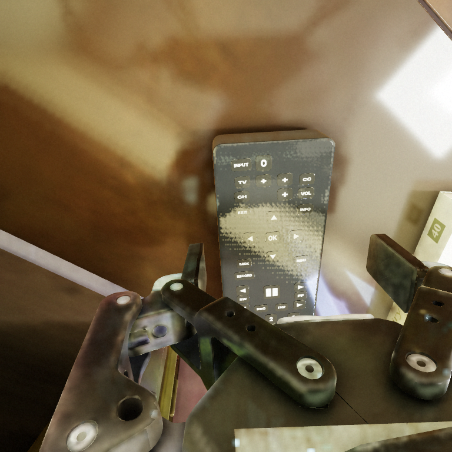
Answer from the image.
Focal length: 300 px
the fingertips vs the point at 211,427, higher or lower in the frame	higher
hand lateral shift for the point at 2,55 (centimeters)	left by 13.4
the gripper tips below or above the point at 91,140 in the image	below
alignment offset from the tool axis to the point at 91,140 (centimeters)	left by 10.2, then up by 5.6
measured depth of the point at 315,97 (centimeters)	15.0
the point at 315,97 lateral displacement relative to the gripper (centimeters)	right by 1.4
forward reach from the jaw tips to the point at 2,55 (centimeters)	0.6
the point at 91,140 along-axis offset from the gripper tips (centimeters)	1.1
